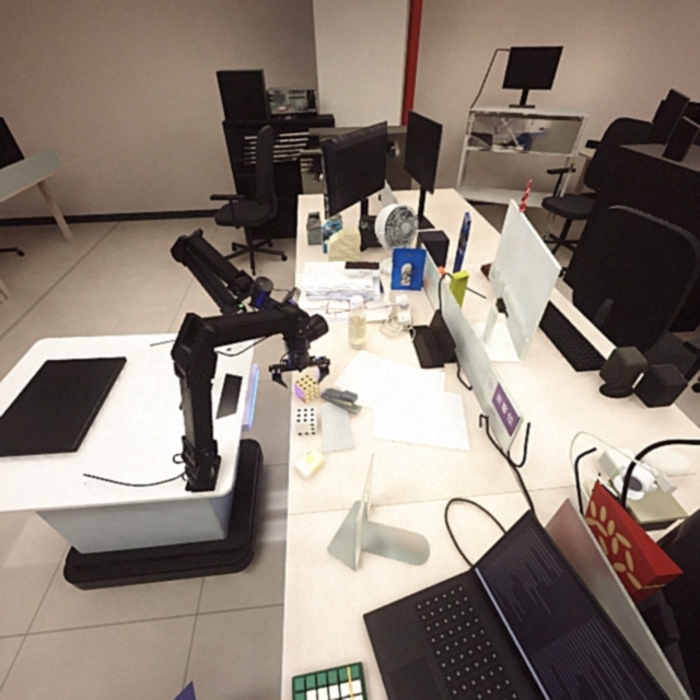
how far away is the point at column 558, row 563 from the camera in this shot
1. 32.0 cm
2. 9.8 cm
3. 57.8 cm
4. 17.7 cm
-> 3.
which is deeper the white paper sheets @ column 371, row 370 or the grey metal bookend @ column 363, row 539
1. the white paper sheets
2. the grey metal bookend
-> 1.
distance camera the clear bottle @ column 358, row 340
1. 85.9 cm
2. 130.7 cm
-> 2.
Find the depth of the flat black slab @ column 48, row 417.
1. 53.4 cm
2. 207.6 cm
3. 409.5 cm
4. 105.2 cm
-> 4.
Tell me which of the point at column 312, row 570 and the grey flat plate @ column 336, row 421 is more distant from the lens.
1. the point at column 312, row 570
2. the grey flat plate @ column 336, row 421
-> 2.
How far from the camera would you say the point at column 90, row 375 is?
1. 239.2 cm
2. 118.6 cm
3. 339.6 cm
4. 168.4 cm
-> 2.
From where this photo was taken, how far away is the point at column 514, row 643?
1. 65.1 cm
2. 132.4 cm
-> 1.
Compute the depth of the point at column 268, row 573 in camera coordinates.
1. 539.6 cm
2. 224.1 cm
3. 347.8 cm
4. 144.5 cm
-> 4.
